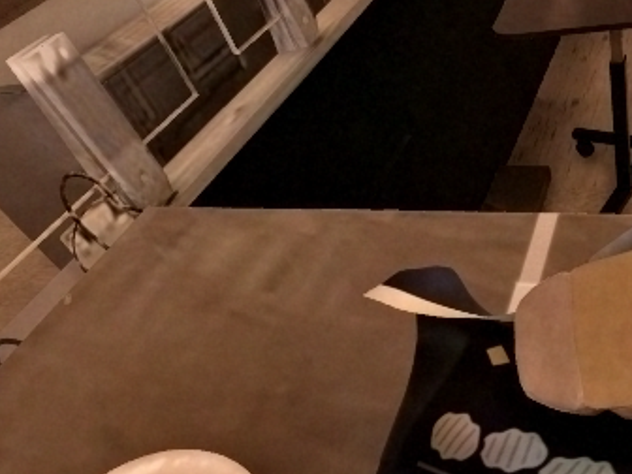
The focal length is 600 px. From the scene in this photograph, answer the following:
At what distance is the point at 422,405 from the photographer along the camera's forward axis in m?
0.159

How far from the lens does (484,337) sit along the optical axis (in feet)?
0.537

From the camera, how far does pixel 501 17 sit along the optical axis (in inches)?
45.49

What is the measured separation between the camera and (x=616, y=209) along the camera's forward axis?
1.445m

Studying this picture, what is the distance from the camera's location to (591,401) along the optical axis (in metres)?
0.112

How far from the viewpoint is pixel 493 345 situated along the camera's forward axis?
161 mm

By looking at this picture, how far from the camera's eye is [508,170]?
5.868 ft

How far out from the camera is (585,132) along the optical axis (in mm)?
1714
